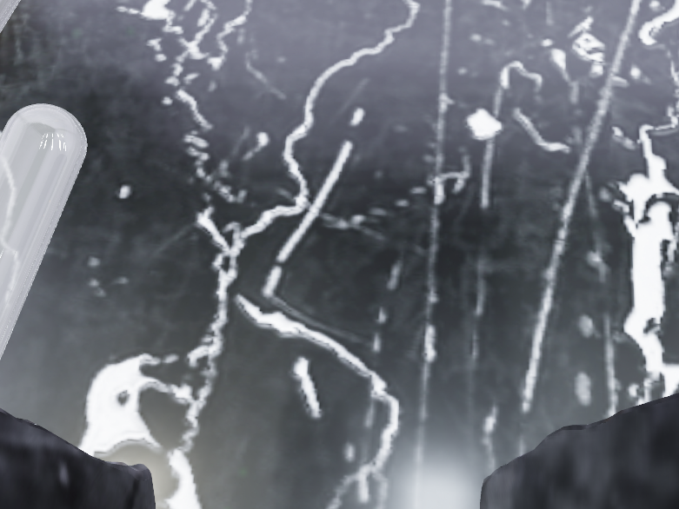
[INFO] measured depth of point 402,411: 5.0 inches
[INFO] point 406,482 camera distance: 4.9 inches
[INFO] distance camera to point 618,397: 5.0 inches
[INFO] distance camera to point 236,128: 5.7 inches
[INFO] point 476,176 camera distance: 5.6 inches
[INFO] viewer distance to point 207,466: 5.0 inches
